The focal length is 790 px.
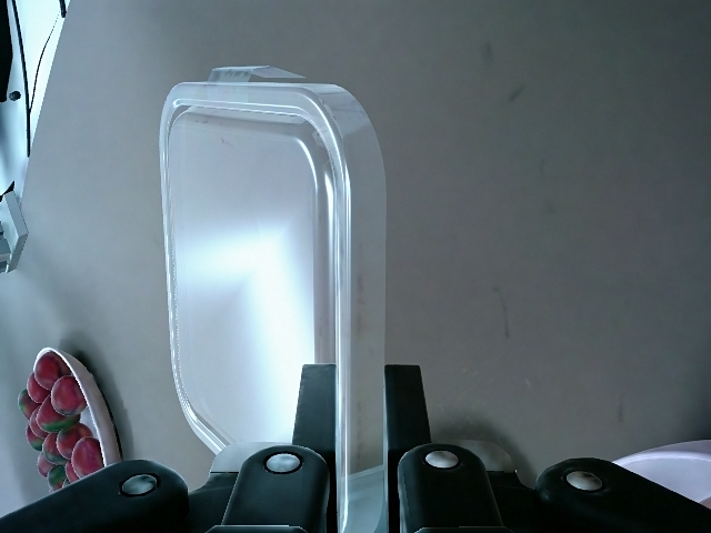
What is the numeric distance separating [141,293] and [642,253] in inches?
15.97

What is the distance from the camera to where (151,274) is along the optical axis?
556mm

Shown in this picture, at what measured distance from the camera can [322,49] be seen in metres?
0.366

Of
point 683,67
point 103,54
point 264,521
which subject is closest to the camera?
point 264,521

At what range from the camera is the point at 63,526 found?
9.3cm

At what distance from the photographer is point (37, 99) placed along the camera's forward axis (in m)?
0.687

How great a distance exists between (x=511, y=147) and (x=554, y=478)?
0.202 meters

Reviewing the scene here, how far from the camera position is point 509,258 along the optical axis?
30.0 centimetres

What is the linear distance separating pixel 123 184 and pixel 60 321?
0.737 feet

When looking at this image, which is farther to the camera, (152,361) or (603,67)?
(152,361)

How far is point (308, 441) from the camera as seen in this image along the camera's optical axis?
12.0 centimetres

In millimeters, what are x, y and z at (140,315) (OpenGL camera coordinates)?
(-159, -37, -584)

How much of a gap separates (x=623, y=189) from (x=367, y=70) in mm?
134

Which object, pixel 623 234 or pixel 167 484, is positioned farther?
pixel 623 234

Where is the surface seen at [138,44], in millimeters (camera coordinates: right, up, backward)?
(-141, 144, -513)

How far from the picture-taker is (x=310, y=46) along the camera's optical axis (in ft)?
1.223

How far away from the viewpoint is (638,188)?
0.831 feet
